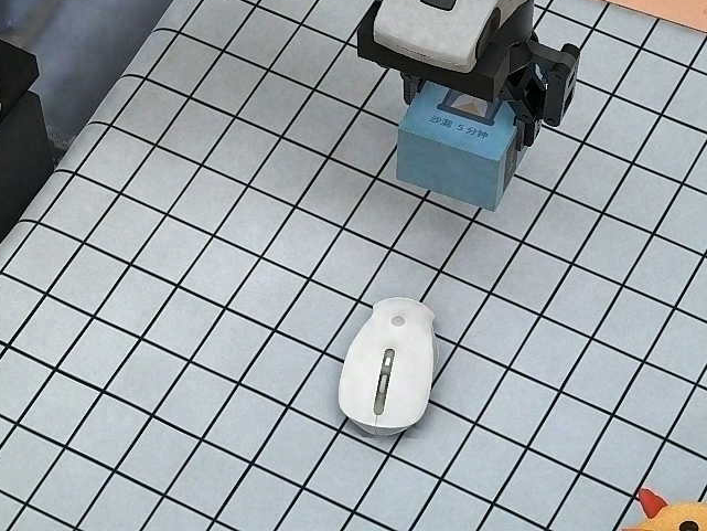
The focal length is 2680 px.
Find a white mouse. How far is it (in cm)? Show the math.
Location: (385, 346)
Edges: (372, 434), (406, 298)
Size in pixels = √((406 - 372)² + (434 - 298)²) = 140 px
Physical size ≈ 9.8 cm
Distance from the camera = focal length × physical size / size in pixels = 2680 × 9.8 / 140 = 187.6 cm
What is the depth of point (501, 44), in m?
1.662
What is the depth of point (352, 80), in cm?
193.0
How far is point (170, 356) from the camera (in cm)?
179.3
